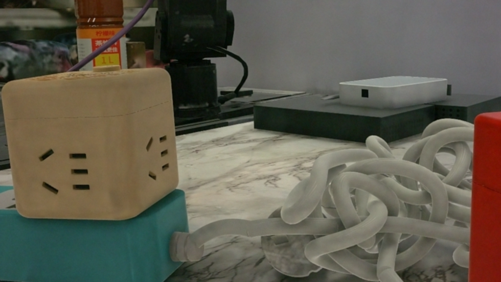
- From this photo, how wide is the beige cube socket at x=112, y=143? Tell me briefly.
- Approximately 7.1 cm.
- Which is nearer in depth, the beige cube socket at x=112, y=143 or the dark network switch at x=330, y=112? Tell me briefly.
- The beige cube socket, by the look of it.
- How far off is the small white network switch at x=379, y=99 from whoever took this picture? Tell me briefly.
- Approximately 62.1 cm.
